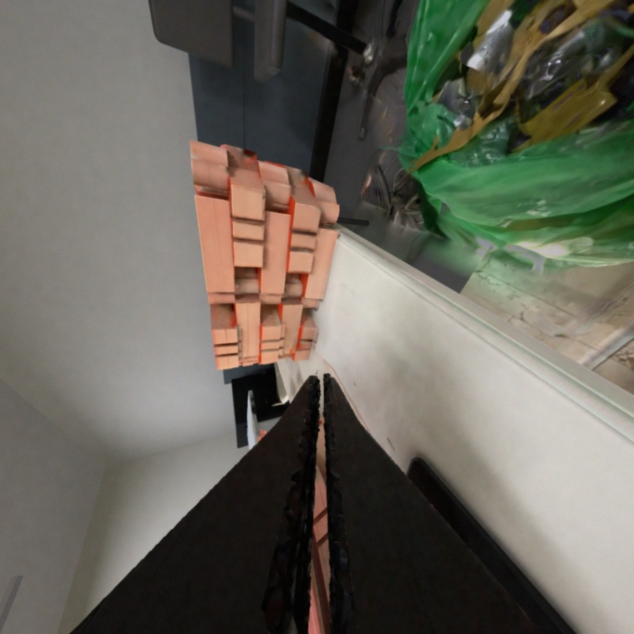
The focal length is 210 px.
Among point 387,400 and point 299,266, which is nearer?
point 387,400

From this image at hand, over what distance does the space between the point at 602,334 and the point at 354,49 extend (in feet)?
4.980

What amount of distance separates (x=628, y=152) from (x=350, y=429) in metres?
0.575

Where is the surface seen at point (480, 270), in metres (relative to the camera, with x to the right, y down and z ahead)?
(0.623, -0.178, 0.802)

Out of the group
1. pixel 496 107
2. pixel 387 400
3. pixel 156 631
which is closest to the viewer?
pixel 156 631

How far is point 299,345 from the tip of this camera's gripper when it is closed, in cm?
39.6

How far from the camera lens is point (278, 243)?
1.101 feet

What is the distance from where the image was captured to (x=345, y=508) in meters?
0.033

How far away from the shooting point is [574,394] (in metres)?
0.131

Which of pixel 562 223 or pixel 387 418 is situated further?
pixel 562 223

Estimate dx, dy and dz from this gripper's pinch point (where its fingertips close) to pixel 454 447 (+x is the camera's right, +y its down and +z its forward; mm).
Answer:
(127, 92, 105)

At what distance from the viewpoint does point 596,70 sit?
0.361m

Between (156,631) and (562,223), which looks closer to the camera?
(156,631)

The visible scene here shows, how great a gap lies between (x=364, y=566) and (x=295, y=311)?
406 mm

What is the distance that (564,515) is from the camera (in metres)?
0.135

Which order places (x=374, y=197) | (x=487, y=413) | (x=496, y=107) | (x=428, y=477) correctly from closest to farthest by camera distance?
(x=487, y=413)
(x=428, y=477)
(x=496, y=107)
(x=374, y=197)

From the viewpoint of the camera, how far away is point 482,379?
17.2 centimetres

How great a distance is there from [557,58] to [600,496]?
691 millimetres

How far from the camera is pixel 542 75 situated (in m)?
0.402

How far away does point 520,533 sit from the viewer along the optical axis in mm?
157

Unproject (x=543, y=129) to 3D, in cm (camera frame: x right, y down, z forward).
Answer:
(44.8, -37.2, 41.7)

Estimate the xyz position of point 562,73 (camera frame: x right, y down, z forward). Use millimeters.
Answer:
(452, -449, 389)

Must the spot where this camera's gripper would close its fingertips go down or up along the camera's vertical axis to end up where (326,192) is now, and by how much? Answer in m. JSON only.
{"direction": "up", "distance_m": 0.237}

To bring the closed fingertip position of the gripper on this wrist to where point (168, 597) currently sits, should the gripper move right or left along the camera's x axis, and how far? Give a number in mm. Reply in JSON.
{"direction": "left", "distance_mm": 19}

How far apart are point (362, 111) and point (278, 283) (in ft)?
4.645

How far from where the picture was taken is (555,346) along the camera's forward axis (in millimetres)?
640

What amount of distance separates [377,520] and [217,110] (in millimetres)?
2024
